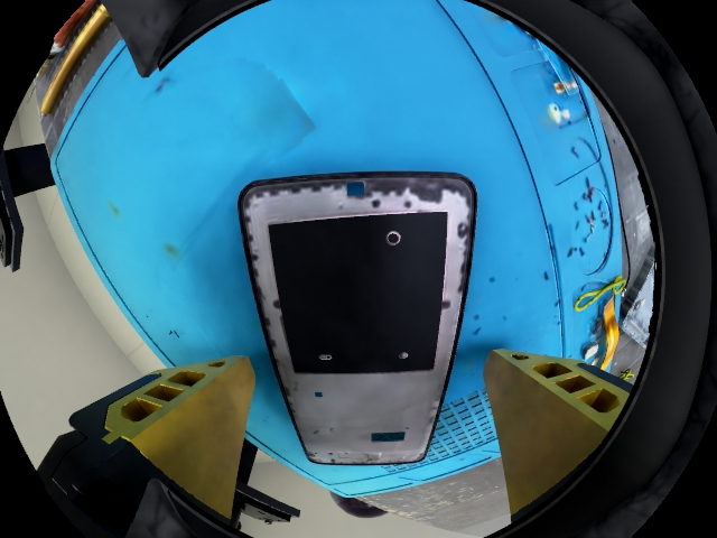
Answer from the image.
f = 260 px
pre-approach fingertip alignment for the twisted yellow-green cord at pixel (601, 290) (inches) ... right by 4; up by 1
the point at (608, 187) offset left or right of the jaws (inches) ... right by 4
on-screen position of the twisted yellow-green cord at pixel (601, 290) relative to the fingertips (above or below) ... above
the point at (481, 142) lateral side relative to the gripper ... right
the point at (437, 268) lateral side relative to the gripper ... right
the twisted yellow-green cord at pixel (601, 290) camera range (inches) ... 3
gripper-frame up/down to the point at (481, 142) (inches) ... up by 3
